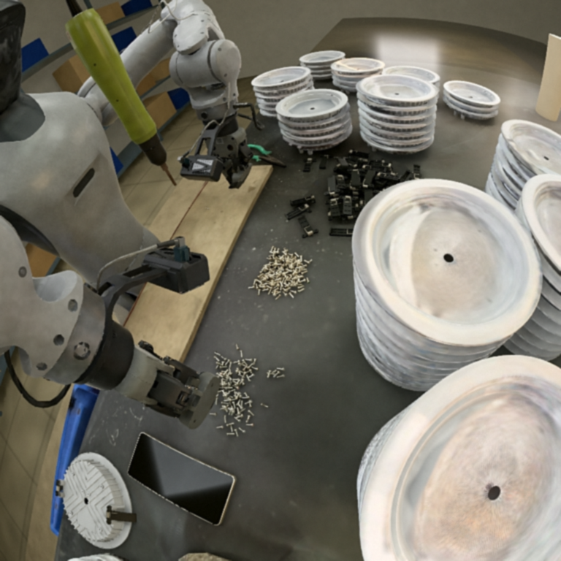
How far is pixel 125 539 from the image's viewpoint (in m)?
0.269

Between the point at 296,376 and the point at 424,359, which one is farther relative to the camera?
the point at 296,376

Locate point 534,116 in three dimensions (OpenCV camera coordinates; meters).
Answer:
(0.843, -0.545, 0.575)

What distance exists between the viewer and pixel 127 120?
0.280 m

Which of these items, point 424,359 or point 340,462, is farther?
point 340,462

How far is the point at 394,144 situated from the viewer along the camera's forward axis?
52.0 cm

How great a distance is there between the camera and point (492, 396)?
0.138 metres

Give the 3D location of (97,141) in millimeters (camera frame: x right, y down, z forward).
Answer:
(-355, -270, 434)

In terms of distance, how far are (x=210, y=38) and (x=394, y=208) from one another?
1.407ft

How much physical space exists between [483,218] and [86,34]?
0.457 metres

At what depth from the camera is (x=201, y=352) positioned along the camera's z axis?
0.428 metres

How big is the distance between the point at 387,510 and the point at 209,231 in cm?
53.1

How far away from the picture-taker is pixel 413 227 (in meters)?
0.251

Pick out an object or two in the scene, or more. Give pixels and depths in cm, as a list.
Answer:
- black phone [160,468]: 32.8 cm

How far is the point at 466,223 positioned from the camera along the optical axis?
0.785 feet

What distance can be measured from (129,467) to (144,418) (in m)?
0.087

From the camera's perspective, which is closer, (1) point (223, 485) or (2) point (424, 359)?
(2) point (424, 359)

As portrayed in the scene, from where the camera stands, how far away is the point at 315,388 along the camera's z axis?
359mm
